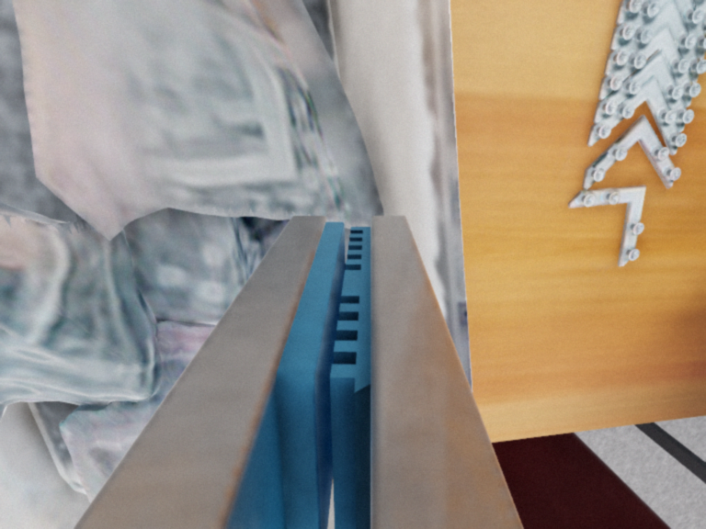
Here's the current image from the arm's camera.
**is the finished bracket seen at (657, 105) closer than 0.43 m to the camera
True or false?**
true

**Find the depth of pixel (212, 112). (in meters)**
Maybe 0.142 m.

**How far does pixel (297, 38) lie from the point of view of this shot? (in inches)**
Pixel (297, 38) sits about 6.0 in away.

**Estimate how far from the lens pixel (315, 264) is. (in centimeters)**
I'd say 6.1 cm.

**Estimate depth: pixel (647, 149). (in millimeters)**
Looks like 237 mm.

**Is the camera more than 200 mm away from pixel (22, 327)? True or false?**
false

